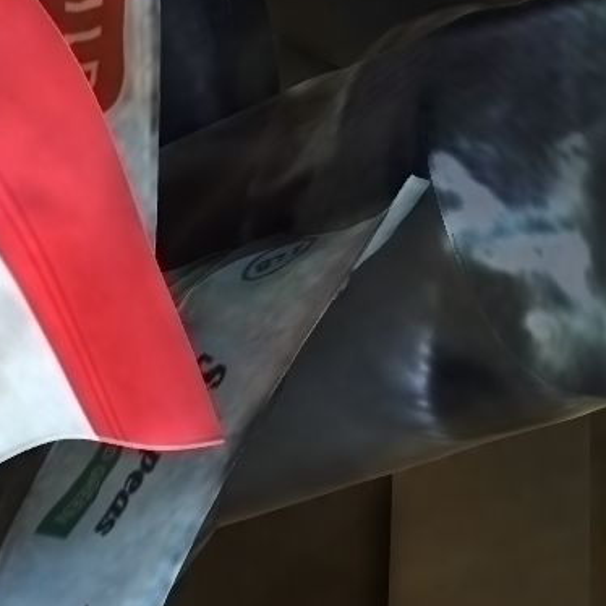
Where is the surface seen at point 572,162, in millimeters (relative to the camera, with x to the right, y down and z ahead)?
(69, -36, 790)

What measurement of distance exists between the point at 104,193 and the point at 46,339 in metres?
0.038

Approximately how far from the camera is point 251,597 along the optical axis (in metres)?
0.968

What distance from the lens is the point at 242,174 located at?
2.690ft

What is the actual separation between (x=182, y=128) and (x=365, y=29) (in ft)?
0.529

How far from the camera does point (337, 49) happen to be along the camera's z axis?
1051mm

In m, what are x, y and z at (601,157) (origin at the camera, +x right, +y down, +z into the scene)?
(0.078, -0.038, 0.799)

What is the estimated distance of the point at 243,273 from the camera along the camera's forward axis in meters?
0.752

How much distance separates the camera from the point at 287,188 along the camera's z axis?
2.619 ft

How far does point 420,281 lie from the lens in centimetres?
75.8

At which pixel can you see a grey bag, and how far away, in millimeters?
(593, 284), 780 millimeters

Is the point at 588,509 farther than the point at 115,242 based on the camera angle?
Yes

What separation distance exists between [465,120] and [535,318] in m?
0.055

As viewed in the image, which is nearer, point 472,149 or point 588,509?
point 472,149

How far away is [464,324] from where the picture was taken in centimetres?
75.5

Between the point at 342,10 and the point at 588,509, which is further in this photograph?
the point at 342,10

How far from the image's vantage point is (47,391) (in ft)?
2.017

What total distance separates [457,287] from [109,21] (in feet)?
0.349
